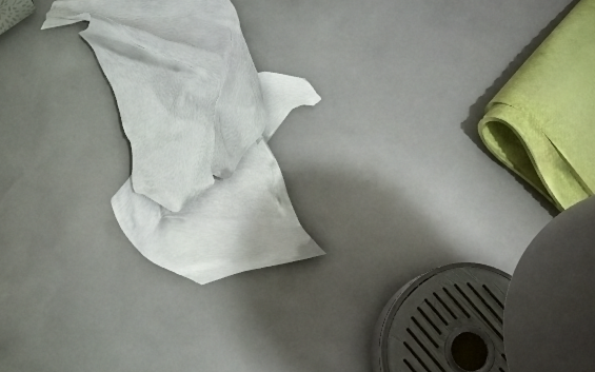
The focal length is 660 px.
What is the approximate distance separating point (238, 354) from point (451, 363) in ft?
0.41

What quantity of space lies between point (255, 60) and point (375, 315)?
18.7 cm

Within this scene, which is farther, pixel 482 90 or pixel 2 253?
pixel 482 90

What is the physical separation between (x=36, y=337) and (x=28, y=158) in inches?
4.37

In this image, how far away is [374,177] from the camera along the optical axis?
43.5cm

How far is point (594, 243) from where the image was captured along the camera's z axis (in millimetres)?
177

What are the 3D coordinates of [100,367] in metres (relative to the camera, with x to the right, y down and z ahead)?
(-0.115, 0.106, 0.383)

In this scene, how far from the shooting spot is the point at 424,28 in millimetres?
470

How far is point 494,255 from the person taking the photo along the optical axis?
0.43 metres

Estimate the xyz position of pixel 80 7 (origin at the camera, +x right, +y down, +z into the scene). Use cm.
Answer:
(-14.6, -12.0, 44.1)

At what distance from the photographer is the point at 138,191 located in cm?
40.4

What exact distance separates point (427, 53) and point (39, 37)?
264 millimetres

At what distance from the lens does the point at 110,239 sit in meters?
0.40

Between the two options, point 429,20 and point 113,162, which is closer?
point 113,162

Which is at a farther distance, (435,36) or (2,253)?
(435,36)

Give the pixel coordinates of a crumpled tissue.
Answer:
(184, 89)

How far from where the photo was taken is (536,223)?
0.44 meters

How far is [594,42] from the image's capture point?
443mm
